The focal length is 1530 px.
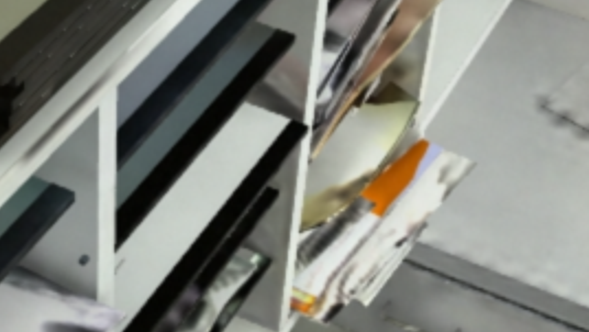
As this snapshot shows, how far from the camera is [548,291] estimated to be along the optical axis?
6.230ft

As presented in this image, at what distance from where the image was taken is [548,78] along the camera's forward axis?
7.279 ft

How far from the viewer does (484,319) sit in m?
1.975

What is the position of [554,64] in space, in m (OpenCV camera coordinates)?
(0.386, -0.150, 2.243)

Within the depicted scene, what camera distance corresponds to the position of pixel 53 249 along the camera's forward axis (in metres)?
0.737

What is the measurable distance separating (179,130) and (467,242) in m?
1.151

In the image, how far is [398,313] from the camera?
80.31 inches

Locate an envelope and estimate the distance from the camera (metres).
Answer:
(392, 97), 1.208 metres

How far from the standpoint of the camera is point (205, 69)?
2.561 feet

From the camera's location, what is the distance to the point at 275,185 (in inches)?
39.50

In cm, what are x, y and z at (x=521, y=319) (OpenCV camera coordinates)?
(29.1, 19.7, 194.4)

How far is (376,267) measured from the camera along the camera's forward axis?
1.131 meters
